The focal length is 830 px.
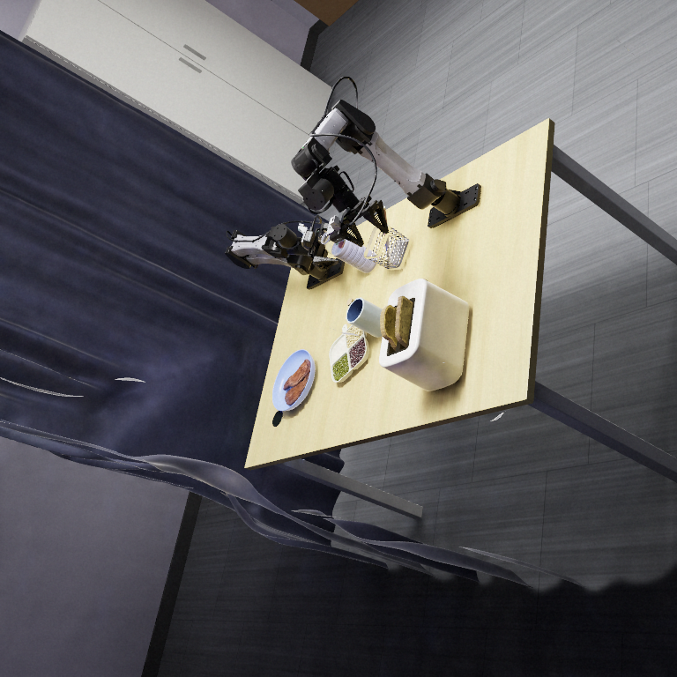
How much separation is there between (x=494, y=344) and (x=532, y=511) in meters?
0.904

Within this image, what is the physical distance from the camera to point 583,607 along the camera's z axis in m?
2.386

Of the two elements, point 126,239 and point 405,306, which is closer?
point 405,306

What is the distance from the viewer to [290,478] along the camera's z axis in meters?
3.450

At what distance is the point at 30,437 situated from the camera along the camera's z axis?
2.733m

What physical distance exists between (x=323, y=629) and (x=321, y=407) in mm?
1221

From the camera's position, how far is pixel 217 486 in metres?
2.554

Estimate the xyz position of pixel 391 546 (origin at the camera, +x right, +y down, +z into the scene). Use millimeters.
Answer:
(154, 598, 2382)

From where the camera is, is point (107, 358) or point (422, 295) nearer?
point (422, 295)

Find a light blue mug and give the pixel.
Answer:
[361,315]

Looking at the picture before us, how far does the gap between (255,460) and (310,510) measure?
37.0cm

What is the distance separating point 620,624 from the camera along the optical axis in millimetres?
2271

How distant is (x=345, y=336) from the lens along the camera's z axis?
8.316ft

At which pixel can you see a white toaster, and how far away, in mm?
(440,315), 2044 mm

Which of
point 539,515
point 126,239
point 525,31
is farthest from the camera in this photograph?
point 525,31

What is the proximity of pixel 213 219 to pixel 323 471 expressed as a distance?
4.482ft

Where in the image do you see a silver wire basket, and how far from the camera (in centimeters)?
[396, 257], 252.0 centimeters

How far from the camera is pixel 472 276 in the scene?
7.155 feet

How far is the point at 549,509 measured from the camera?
2627 millimetres

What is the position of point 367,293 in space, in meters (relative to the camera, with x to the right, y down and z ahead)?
(0.089, -0.142, 2.583)

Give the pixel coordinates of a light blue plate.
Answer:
[291,368]

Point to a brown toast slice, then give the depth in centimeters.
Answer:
(401, 332), 200.3 centimeters
